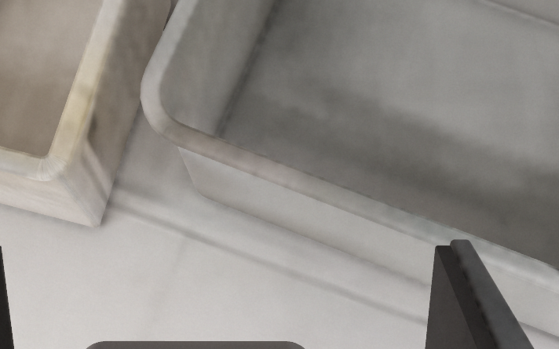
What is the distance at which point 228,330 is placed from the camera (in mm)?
917

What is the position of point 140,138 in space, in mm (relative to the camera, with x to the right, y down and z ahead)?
(-149, -39, 980)

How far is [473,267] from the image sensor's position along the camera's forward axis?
6.95 inches

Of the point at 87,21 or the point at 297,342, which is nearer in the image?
the point at 297,342

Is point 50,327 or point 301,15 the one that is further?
point 301,15

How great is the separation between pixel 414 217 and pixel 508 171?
0.993 feet

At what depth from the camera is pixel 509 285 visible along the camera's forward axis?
0.792 meters

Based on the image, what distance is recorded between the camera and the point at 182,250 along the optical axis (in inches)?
37.09

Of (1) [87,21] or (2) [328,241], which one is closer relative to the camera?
(2) [328,241]

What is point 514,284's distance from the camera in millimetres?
783

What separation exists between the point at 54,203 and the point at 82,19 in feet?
0.852

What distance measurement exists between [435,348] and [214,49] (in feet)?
2.275

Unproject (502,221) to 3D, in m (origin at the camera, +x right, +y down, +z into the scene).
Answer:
(0.231, 0.049, 0.953)

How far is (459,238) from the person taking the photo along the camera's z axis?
0.698m

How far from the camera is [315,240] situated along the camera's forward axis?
938 mm

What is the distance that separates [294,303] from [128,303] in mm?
170

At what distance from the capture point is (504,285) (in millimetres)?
803

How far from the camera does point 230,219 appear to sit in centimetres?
95.3

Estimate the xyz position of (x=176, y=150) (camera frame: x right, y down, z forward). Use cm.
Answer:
(-11.1, -2.5, 97.6)

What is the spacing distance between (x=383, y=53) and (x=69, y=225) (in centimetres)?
38.7

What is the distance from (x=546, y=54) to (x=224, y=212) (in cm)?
39.2
